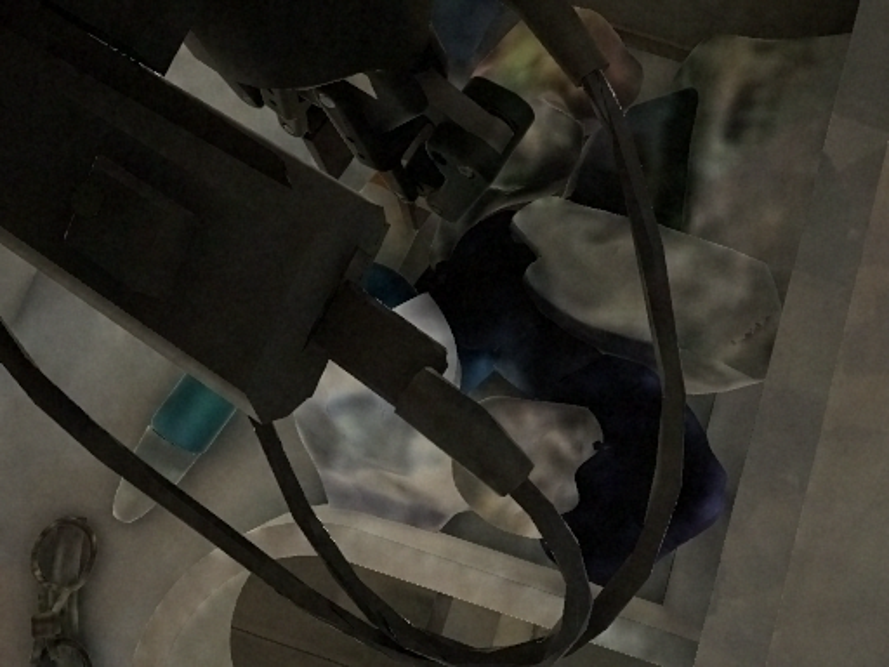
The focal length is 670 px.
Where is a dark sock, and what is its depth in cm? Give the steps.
Pixel: (525, 344)
Endpoints: (458, 241), (563, 376)
Apparent span = sqrt((563 - 458)^2 + (376 - 241)^2) = 171 px
Real span ≈ 7.4 cm
Depth = focal length * real span / apparent span = 670 * 7.4 / 171 = 29.0 cm
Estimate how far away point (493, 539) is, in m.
0.299
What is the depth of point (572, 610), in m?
0.110
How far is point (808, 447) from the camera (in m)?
0.170
